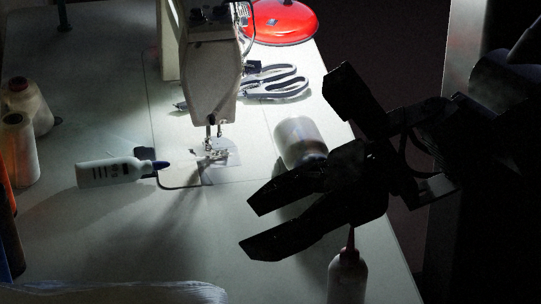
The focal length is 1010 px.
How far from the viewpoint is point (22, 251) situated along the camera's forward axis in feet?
4.208

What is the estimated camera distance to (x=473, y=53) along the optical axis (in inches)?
55.60

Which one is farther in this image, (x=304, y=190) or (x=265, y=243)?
(x=304, y=190)

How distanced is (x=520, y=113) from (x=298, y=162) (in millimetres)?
471

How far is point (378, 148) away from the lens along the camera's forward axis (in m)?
1.038

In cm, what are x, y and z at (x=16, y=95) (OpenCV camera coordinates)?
(-37.4, -8.4, 148.8)

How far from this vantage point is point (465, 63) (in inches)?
57.11

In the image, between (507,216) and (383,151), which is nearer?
(383,151)

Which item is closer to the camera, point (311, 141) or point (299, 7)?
point (311, 141)

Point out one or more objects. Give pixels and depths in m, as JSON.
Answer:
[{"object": "white glue bottle", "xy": [84, 178], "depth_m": 1.406}, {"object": "white industrial sewing machine", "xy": [203, 27], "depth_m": 1.337}, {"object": "white thread cone", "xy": [19, 149], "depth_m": 1.389}]

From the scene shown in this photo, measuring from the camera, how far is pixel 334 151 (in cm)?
111.1

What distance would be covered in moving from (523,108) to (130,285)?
0.514 metres

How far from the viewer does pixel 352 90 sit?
100.0cm

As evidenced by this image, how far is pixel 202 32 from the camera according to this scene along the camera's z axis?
1.333 metres

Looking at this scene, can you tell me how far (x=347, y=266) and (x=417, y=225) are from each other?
1.379 meters

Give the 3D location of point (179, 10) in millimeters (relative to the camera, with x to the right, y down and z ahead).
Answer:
(-127, -197, 1413)

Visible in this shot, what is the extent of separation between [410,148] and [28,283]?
1.721 metres

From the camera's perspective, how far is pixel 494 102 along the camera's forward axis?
3.389ft
